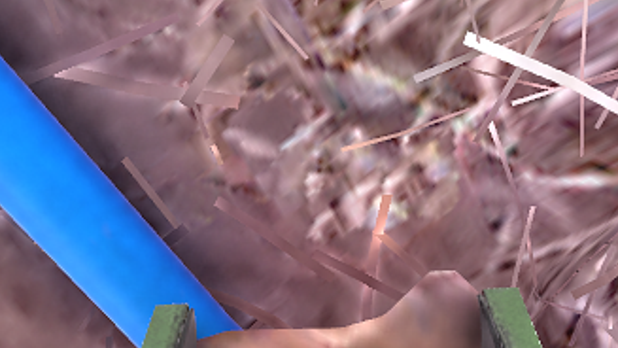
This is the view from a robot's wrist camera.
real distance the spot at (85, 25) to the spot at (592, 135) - 156 mm
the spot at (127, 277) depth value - 204 mm
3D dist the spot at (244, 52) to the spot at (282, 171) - 40 mm
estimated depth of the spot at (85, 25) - 203 mm
